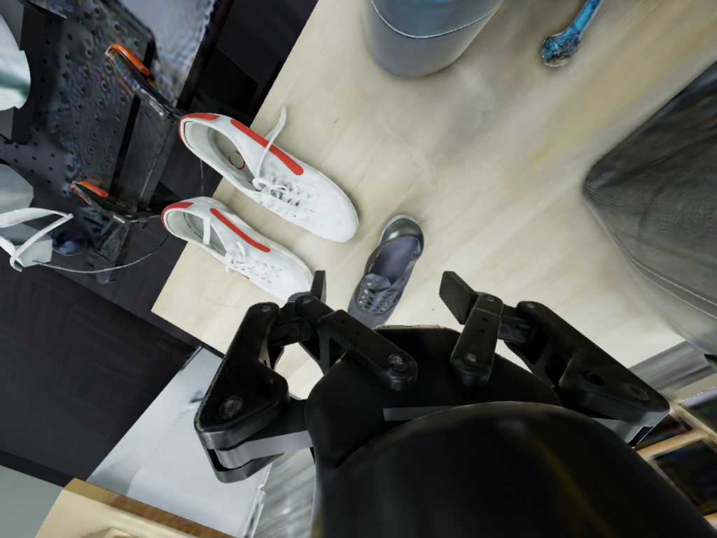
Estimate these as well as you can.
Prompt: What distance is the headset at [15, 206] from the camera at in inches?
Response: 13.5 in

Prompt: Let me know the depth of the clamp at [141, 90]. Report lengths in inches.
Response: 10.9 in

Prompt: How far off is the dark shoe at [377, 304] from whoever took this picture in inches?
Response: 13.5 in

Prompt: How far into the scene is the spot at [453, 8], counting from the camera in inches?
Response: 6.2 in

Prompt: What's the distance to the blue curved rod at [558, 54] from the camera position in inches?
Response: 9.6 in

